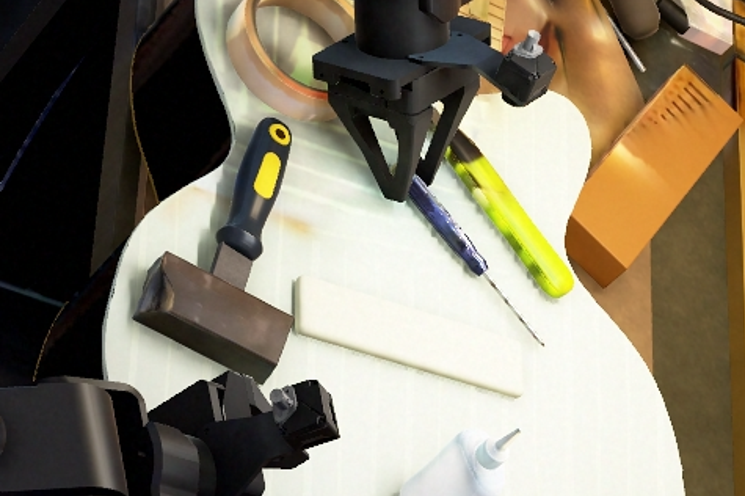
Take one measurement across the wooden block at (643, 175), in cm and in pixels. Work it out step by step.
Real size ≈ 6.3 cm
Endpoints: (608, 147), (679, 203)
Size in pixels = √((679 - 608)² + (203 - 147)²) = 90 px
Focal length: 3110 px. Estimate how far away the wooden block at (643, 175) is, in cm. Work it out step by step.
Distance from the camera = focal length · real size / size in pixels = 3110 · 6.3 / 90 = 217.7 cm
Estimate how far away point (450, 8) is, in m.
1.849
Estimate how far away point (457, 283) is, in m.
1.912
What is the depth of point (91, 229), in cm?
297.4
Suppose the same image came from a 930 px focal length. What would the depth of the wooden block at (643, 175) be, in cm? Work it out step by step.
Distance from the camera = focal length · real size / size in pixels = 930 · 6.3 / 90 = 65.1 cm
